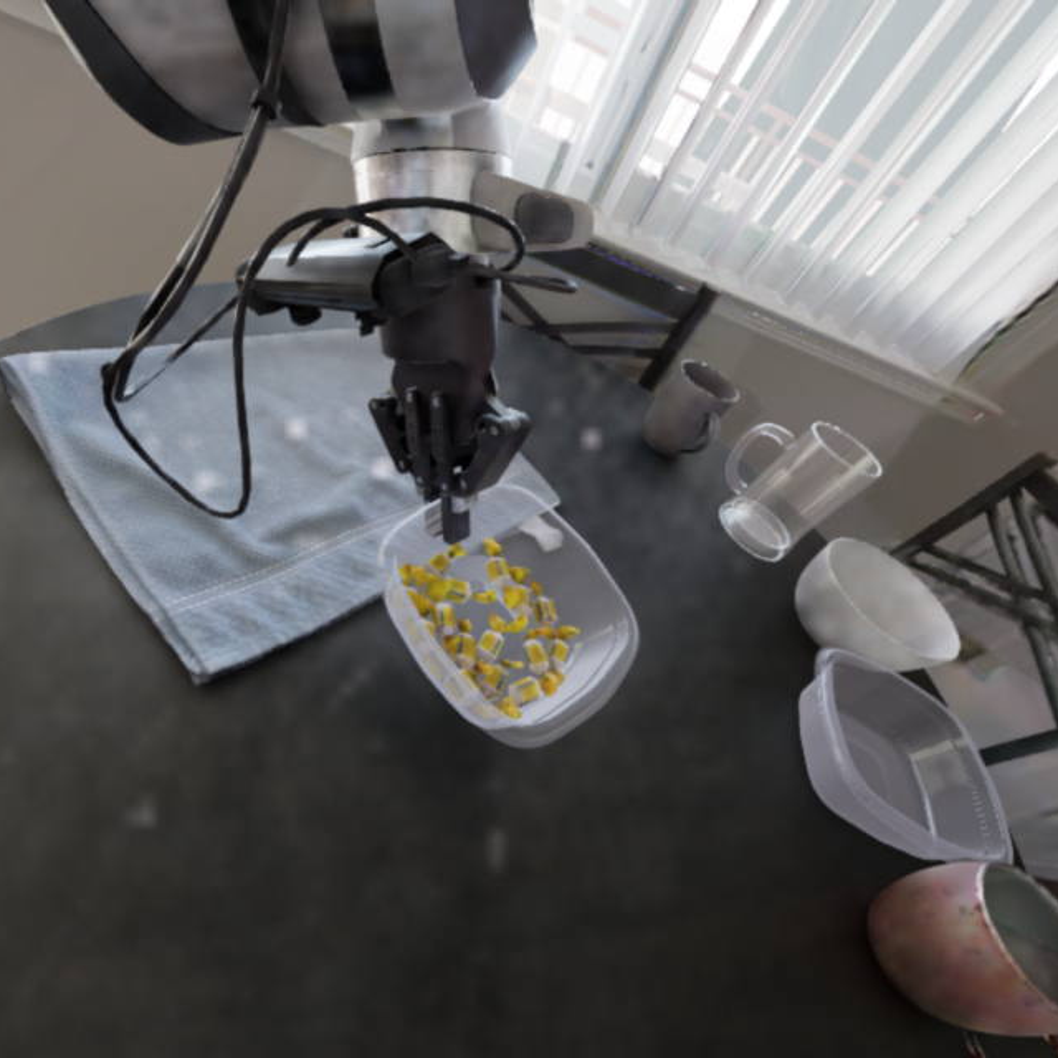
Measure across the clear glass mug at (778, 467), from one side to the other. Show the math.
Real span ≈ 13.5 cm
Opposite edges: (748, 431), (822, 520)
Span in pixels = √((822 − 748)² + (520 − 431)²) = 116 px
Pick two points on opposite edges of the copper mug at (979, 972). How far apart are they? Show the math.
Real span ≈ 11.3 cm
Opposite edges: (940, 1018), (1050, 892)
Span in pixels = √((1050 − 940)² + (1018 − 892)²) = 167 px
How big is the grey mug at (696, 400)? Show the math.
Real span ≈ 13.1 cm
Opposite edges: (662, 453), (717, 371)
Span in pixels = √((717 − 662)² + (453 − 371)²) = 99 px
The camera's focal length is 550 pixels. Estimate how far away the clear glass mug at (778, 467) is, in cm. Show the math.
Distance = focal length × real span ÷ span in pixels = 550 × 13.5 ÷ 116 = 64.0 cm
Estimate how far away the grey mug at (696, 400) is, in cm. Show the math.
Distance = focal length × real span ÷ span in pixels = 550 × 13.1 ÷ 99 = 72.8 cm
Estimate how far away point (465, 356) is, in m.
0.316
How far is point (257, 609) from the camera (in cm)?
40.0
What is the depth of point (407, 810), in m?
0.356
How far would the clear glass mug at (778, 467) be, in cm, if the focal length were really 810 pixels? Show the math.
Distance = focal length × real span ÷ span in pixels = 810 × 13.5 ÷ 116 = 94.3 cm
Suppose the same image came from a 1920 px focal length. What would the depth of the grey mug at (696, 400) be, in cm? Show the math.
Distance = focal length × real span ÷ span in pixels = 1920 × 13.1 ÷ 99 = 254.1 cm
